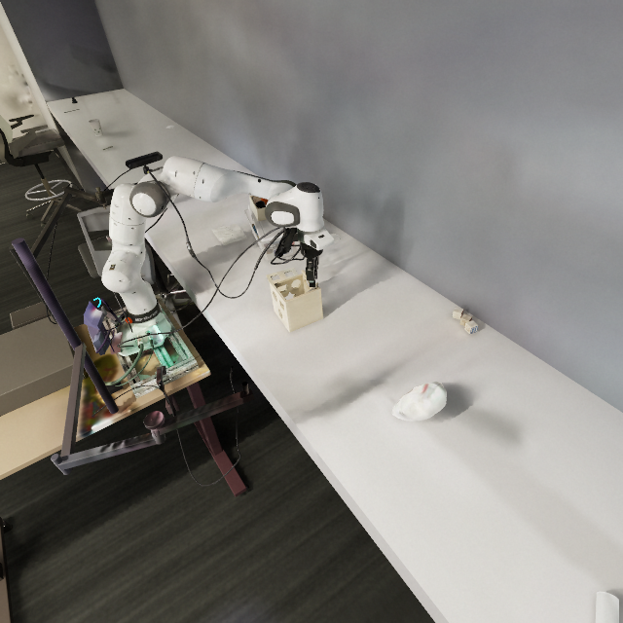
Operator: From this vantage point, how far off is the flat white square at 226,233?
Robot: 2.13 meters
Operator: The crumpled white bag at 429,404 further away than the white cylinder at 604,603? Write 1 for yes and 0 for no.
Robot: 1
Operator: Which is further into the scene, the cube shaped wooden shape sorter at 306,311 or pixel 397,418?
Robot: the cube shaped wooden shape sorter at 306,311
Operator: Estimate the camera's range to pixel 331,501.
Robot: 2.16 meters
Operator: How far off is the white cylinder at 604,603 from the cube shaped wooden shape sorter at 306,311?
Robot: 1.08 meters
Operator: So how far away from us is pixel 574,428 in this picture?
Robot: 1.19 meters
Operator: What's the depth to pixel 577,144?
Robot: 1.01 meters
